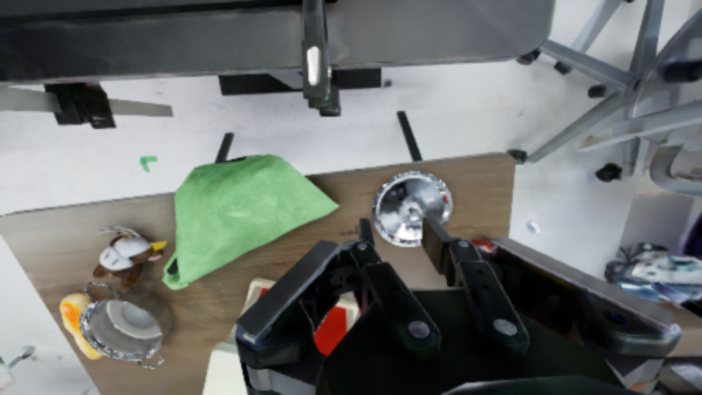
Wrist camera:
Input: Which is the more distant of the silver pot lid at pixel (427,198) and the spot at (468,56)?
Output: The silver pot lid at pixel (427,198)
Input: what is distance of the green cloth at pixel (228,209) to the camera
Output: 0.272m
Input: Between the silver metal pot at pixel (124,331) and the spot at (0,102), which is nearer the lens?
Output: The spot at (0,102)
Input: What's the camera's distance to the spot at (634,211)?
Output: 1.069m
